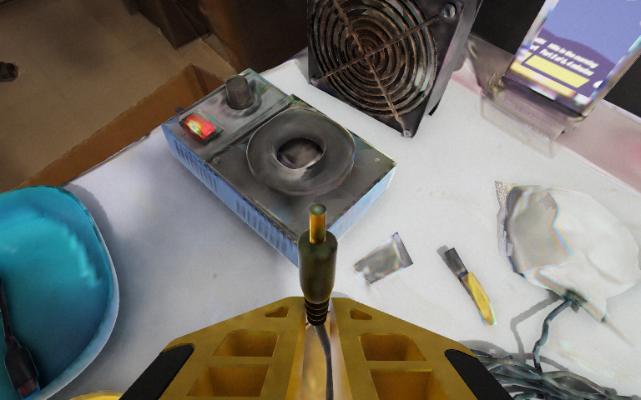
(1) What's the along-axis gap between the gripper tips and the blue solder pot near (261, 157)?
Solution: 13.2 centimeters.
(2) If I'm the end effector, what's the offset to the cooling fan near (406, 62) from my fingertips?
Solution: 6.5 centimeters to the right, 4.8 centimeters up and 19.3 centimeters forward.
(3) Must the jaws be moved left so they line up with the small silvery rectangle near (377, 267)?
Solution: No.
(4) would 5 centimeters of forward travel leave the gripper short of the small silvery rectangle near (377, 267)
Solution: Yes.
(5) What's the fingertip-to-target distance if the target is the crumpled whitish sheet near (532, 227)?
Solution: 20.3 centimeters.
(6) whats the distance gripper tips -> the blue tray near (37, 258)
Solution: 24.3 centimeters.
